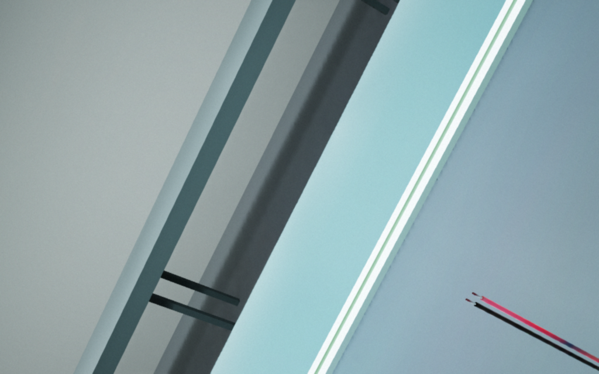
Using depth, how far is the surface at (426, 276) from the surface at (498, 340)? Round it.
It's about 12 centimetres.
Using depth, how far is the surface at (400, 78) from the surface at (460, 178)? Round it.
Estimated: 28 centimetres.
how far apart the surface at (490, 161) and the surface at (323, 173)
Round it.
About 42 centimetres.
